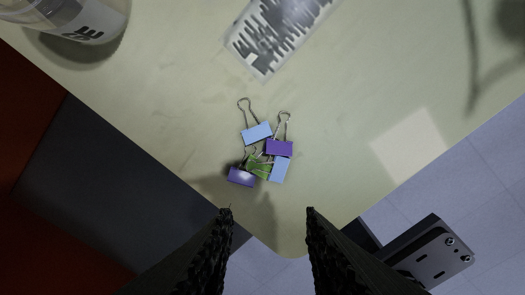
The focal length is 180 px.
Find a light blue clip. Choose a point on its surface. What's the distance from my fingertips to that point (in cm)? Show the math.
Where the fingertips would meet: pixel (268, 218), depth ≈ 9.7 cm
Light blue clip: pixel (280, 172), depth ≈ 20.6 cm
Ahead = object depth - fingertip depth = 20.6 - 9.7 = 10.9 cm
Right of the fingertips ≈ 1.7 cm
Down from the fingertips ≈ -0.9 cm
Total distance = sqrt(ahead^2 + right^2 + down^2) = sqrt(10.9^2 + 1.7^2 + (-0.9)^2) = 11.1 cm
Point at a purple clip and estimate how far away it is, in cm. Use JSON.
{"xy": [269, 149], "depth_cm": 19.1}
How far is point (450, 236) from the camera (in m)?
0.211
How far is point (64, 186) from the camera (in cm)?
57.4
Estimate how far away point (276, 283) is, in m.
1.280
